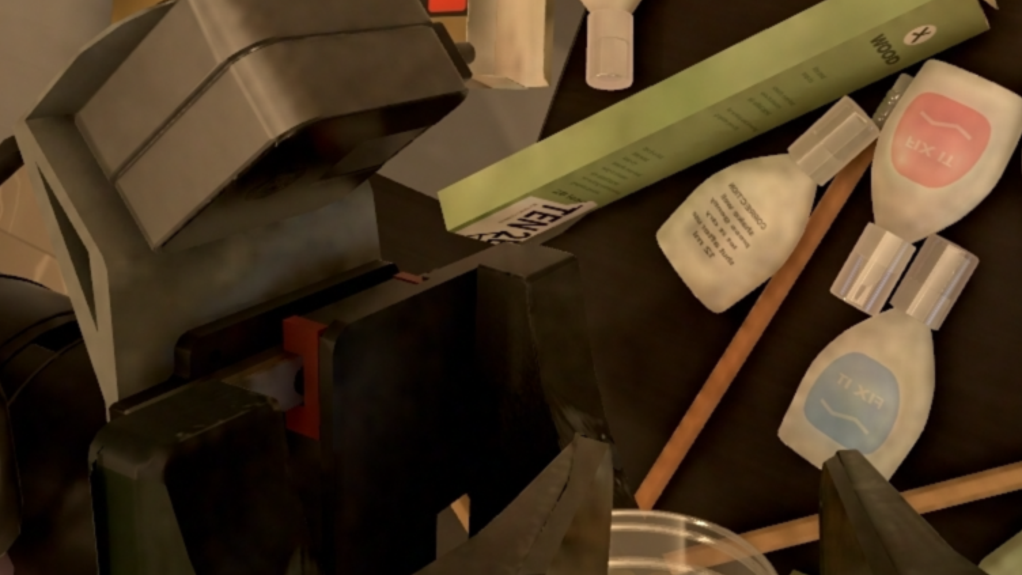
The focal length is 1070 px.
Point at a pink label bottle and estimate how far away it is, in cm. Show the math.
Location: (972, 121)
Edges: (899, 237), (979, 76)
Span in the image = sqrt((979 - 899)^2 + (237 - 76)^2) = 180 px
Actual span: about 5.3 cm
Depth = focal length * actual span / span in the image = 1070 * 5.3 / 180 = 31.5 cm
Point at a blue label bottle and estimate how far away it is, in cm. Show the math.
Location: (888, 404)
Edges: (812, 362), (923, 426)
Span in the image = sqrt((923 - 812)^2 + (426 - 362)^2) = 128 px
Actual span: about 3.8 cm
Depth = focal length * actual span / span in the image = 1070 * 3.8 / 128 = 31.8 cm
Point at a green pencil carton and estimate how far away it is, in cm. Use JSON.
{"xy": [841, 38], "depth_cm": 31.2}
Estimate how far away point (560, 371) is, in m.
0.215
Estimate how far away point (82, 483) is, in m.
0.190
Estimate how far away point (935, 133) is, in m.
0.317
